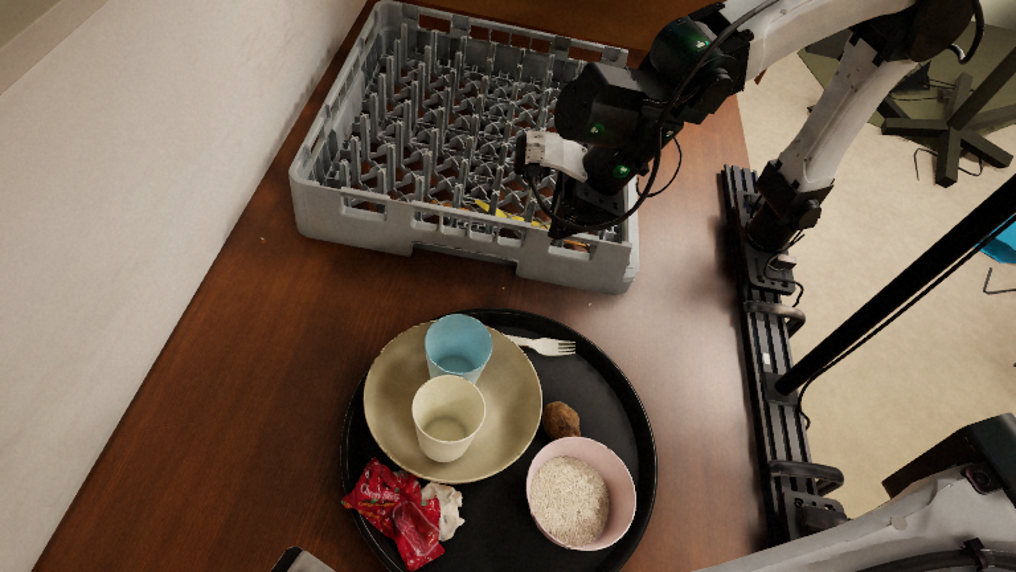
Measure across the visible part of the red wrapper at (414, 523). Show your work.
Real size ≈ 11.6 cm
Edges: (362, 473), (443, 552)
Size in the image = √((443 - 362)² + (552 - 473)²) = 113 px
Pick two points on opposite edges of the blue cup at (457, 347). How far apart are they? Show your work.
Real size ≈ 7.8 cm
Edges: (424, 343), (492, 353)
Size in the image = √((492 - 424)² + (353 - 343)²) = 69 px
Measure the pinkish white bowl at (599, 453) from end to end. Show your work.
Real size ≈ 11.7 cm
Edges: (526, 493), (634, 493)
Size in the image = 634 - 526 = 108 px
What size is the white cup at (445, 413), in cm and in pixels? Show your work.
Real size ≈ 9.5 cm
Edges: (426, 454), (463, 378)
Size in the image = √((463 - 426)² + (454 - 378)²) = 85 px
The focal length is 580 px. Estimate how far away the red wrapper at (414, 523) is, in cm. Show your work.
Distance from the camera = focal length × real size / size in the image = 580 × 11.6 / 113 = 59.5 cm
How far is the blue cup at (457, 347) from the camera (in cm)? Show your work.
Distance from the camera = focal length × real size / size in the image = 580 × 7.8 / 69 = 65.6 cm
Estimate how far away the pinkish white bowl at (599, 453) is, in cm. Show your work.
Distance from the camera = focal length × real size / size in the image = 580 × 11.7 / 108 = 62.8 cm
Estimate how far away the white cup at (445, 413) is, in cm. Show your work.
Distance from the camera = focal length × real size / size in the image = 580 × 9.5 / 85 = 64.8 cm
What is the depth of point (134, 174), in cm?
57.8
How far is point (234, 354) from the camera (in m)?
0.707
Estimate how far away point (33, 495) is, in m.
0.529
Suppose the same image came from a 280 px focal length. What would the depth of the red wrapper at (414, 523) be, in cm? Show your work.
Distance from the camera = focal length × real size / size in the image = 280 × 11.6 / 113 = 28.7 cm
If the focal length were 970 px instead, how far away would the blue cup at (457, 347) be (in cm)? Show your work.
Distance from the camera = focal length × real size / size in the image = 970 × 7.8 / 69 = 109.7 cm
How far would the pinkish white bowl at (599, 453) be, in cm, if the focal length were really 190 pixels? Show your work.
Distance from the camera = focal length × real size / size in the image = 190 × 11.7 / 108 = 20.6 cm
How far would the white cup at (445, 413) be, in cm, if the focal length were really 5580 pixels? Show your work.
Distance from the camera = focal length × real size / size in the image = 5580 × 9.5 / 85 = 623.6 cm
